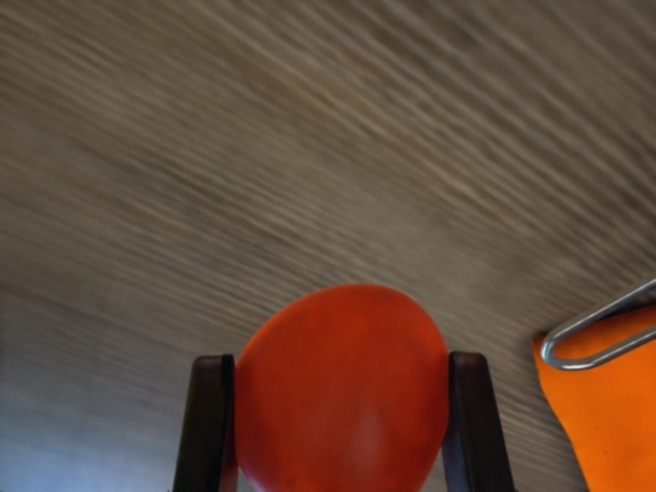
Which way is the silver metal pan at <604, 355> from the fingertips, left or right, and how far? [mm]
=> right: 76 millimeters
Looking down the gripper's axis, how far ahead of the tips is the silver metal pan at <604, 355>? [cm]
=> about 3.6 centimeters
